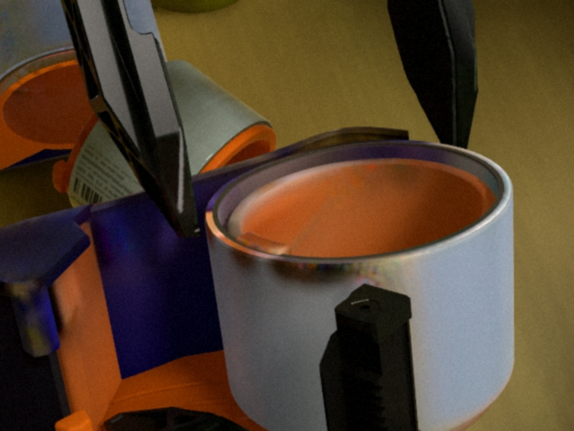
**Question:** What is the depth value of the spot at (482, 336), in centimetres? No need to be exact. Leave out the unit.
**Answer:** 21

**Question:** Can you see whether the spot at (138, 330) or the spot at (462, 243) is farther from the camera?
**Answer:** spot at (138, 330)

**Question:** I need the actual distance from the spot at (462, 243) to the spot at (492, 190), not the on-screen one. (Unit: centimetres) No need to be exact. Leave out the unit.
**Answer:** 4

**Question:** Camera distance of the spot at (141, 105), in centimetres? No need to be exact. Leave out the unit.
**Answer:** 21

